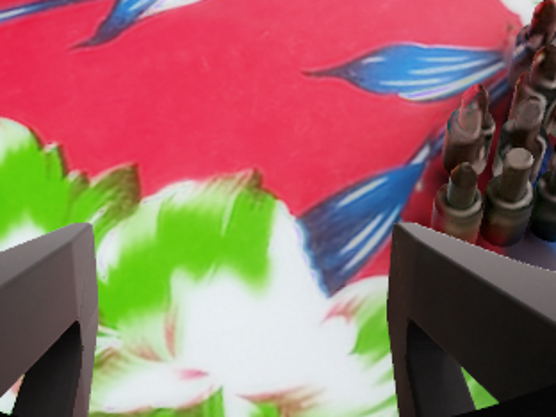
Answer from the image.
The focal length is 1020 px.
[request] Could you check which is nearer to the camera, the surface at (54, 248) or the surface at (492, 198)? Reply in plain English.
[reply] Going with the surface at (54, 248).
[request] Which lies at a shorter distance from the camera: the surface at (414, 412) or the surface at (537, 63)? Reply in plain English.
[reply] That's the surface at (414, 412).
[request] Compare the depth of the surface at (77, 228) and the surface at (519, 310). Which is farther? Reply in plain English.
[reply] That would be the surface at (77, 228).
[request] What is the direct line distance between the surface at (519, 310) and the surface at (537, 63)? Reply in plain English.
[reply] Just about 168 mm.
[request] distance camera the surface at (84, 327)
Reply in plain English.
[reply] Close to 123 mm.
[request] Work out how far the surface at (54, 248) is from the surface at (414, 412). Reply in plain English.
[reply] My estimate is 45 mm.
